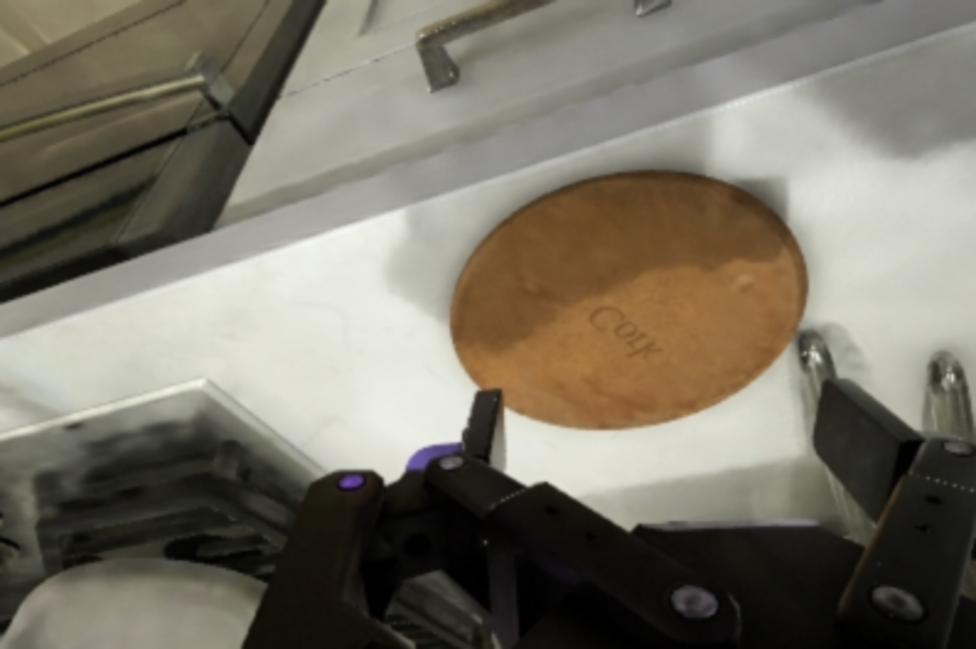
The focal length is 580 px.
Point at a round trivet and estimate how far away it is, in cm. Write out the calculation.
Location: (610, 345)
Edges: (452, 299), (806, 299)
Apparent size = 806 − 452 = 354 px
Physical size ≈ 17.7 cm
Depth = focal length × physical size ÷ apparent size = 580 × 17.7 ÷ 354 = 29.0 cm
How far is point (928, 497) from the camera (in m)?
0.094
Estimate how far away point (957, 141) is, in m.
0.236
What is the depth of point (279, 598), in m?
0.084
